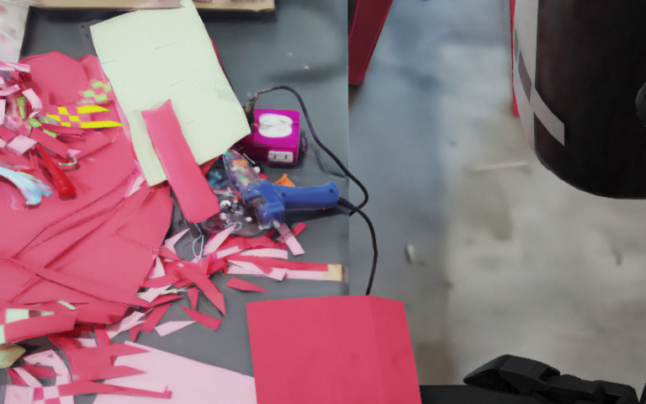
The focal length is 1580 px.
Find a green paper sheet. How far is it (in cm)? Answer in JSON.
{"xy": [136, 87], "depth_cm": 186.1}
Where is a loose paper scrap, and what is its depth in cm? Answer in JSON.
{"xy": [282, 252], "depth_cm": 170.0}
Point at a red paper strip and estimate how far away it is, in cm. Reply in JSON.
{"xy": [174, 149], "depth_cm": 176.7}
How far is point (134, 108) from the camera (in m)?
1.836
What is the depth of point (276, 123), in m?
1.799
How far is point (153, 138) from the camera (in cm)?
178.8
